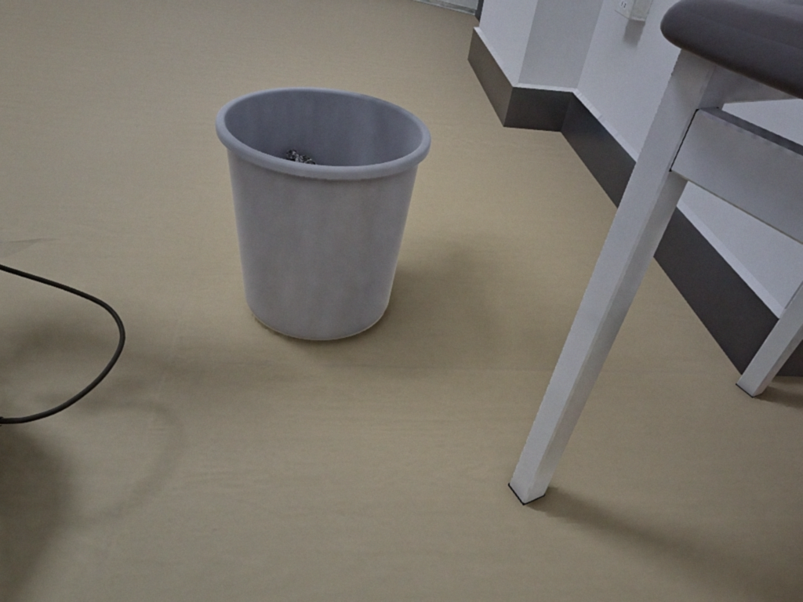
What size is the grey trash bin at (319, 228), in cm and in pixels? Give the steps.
True size: about 30.2 cm
Opposite edges: (270, 328), (334, 89)
Size in the image = sqrt((334 - 270)^2 + (328 - 89)^2) = 247 px
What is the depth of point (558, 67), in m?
1.31
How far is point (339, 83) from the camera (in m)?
1.47
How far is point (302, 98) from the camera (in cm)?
71.3
